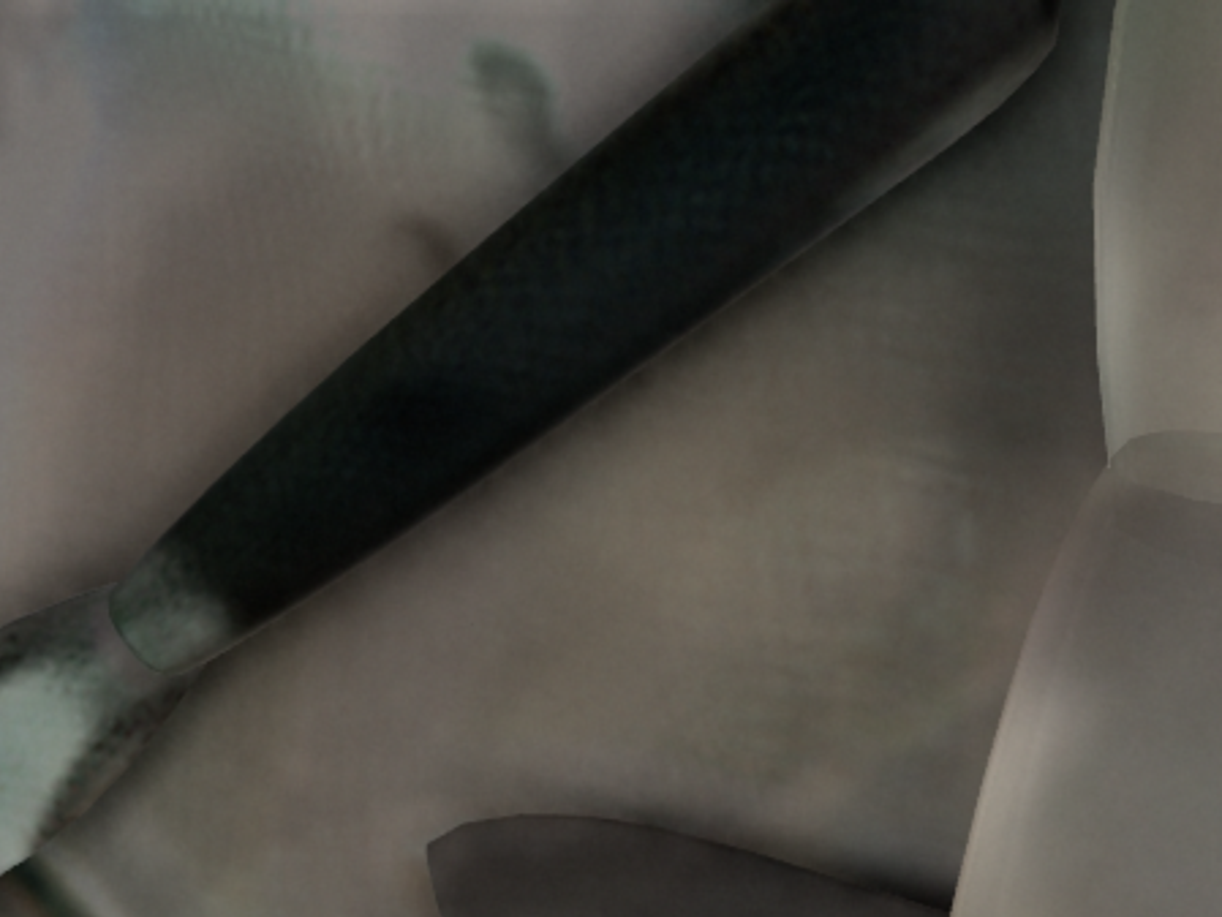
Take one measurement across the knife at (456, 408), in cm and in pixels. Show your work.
True size ≈ 1.6 cm
Edge pixels: (389, 321), (502, 467)
Apparent size = √((502 − 389)² + (467 − 321)²) = 185 px
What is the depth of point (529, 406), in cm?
20.9
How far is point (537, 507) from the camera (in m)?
0.220
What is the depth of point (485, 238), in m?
0.217
